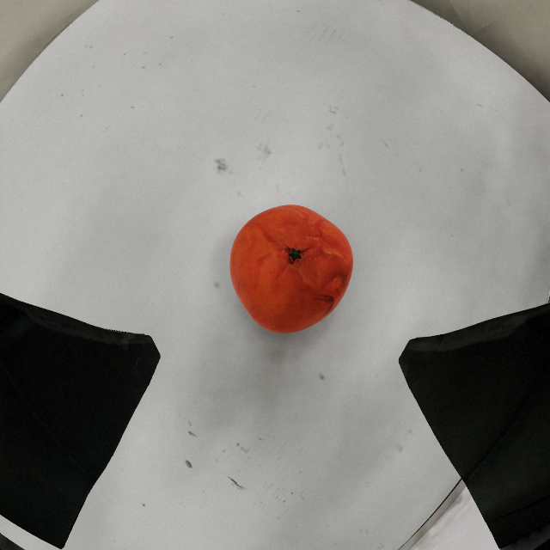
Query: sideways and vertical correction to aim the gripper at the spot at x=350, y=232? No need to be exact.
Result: right 5 centimetres and up 0 centimetres
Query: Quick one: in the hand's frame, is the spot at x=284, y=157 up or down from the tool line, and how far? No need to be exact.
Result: up 5 centimetres
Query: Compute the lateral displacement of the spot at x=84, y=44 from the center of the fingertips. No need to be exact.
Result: left 25 centimetres
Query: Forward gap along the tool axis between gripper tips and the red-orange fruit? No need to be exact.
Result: about 3 centimetres
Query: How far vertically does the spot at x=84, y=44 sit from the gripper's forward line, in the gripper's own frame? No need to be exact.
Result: up 24 centimetres
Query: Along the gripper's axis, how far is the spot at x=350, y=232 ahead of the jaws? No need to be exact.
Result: about 11 centimetres
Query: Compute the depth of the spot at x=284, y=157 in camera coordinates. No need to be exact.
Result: about 20 centimetres
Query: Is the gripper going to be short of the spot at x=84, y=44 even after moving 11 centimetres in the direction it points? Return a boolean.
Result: true
